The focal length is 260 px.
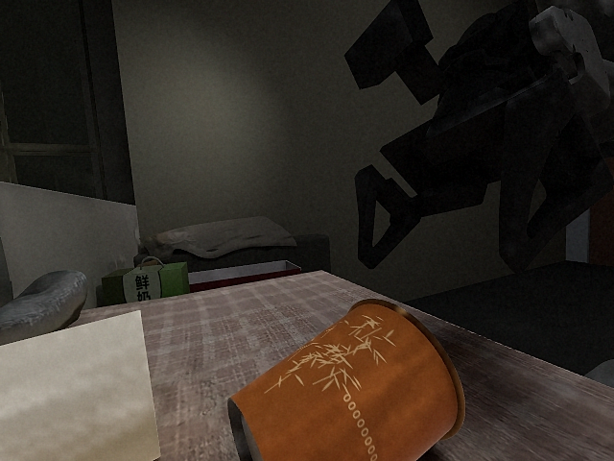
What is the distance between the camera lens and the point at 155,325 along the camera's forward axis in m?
0.303

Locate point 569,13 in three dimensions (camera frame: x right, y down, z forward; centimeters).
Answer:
(22.5, -18.6, 22.0)

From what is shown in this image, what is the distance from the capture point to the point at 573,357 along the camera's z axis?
3.452 feet

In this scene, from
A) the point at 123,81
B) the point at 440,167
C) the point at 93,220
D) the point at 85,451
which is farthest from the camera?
the point at 123,81

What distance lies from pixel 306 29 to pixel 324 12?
16.1 cm

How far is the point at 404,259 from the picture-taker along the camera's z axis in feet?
5.730

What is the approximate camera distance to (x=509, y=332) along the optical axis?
1276mm

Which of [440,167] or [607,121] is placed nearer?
[440,167]

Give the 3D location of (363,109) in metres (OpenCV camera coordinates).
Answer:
(0.342, -0.733, 1.558)

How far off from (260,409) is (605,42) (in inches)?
26.41

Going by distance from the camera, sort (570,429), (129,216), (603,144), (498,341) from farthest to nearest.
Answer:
(498,341) → (129,216) → (603,144) → (570,429)

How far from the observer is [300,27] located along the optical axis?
137.8 cm

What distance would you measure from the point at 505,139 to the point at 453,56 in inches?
6.10

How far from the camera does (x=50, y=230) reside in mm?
457

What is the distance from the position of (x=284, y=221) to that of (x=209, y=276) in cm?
50.8

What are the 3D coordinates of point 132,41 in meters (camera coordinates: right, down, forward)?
(-0.742, -0.804, 1.091)

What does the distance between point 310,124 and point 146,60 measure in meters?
0.797

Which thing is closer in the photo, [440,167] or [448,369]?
[448,369]

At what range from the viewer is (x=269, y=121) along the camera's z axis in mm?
1337

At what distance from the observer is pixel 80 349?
0.113m

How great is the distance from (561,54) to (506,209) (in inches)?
7.94

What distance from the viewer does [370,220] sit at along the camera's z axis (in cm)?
19.0

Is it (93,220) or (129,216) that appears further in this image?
(129,216)
